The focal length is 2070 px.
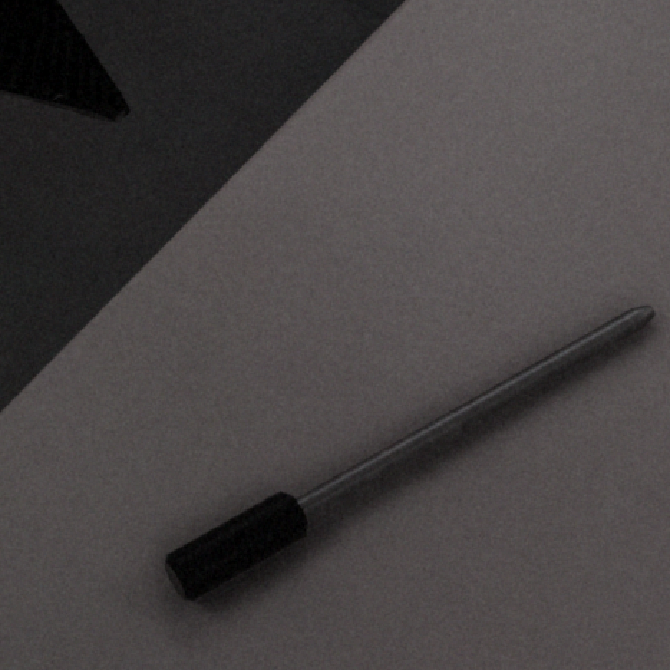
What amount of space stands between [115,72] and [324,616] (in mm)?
1216

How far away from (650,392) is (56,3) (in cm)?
26.9

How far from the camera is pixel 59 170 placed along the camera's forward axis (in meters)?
1.614

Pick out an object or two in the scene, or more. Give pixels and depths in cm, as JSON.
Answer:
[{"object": "rod", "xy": [213, 558], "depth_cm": 49.7}]

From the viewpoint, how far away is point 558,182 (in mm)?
574

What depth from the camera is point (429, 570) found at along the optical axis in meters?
0.508

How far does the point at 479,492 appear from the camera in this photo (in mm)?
520

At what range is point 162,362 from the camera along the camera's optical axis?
546 millimetres

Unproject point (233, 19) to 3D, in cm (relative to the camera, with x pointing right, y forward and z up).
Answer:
(-8.4, 170.1, 26.1)

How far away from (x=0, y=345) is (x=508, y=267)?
3.299 ft

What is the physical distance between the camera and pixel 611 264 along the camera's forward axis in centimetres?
55.8

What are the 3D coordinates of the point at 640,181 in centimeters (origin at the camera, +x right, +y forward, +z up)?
(8.4, 57.3, 4.2)

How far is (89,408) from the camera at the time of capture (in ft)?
1.767

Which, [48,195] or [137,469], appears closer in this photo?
[137,469]

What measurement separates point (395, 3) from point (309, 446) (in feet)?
3.984

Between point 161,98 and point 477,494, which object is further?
point 161,98

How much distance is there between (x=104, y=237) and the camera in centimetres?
157.4

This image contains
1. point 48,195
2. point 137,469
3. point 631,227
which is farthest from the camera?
point 48,195
